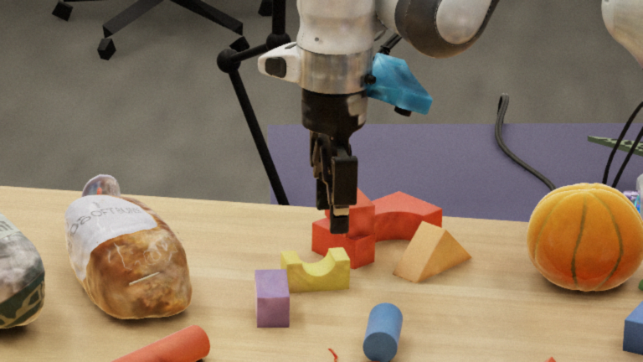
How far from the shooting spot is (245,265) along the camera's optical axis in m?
2.945

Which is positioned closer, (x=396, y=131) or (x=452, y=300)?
(x=452, y=300)

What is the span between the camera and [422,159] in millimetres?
3582

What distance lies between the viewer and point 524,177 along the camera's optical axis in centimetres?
352.1

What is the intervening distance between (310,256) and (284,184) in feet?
1.718

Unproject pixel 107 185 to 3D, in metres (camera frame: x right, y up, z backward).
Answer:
(-0.257, -0.006, -2.979)

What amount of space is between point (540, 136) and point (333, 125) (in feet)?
3.093

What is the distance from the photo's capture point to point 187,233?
3030 mm

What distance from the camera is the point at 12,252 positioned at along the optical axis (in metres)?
2.729

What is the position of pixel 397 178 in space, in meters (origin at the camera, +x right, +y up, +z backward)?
(0.107, 0.003, -3.511)

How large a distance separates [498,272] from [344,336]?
258 mm

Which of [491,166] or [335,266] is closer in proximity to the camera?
[335,266]

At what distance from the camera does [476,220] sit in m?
3.083

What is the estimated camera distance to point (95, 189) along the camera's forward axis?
297.5 centimetres

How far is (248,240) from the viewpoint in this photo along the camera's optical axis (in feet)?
9.889

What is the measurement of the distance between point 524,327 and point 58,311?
1.738ft

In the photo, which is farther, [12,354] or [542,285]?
[542,285]
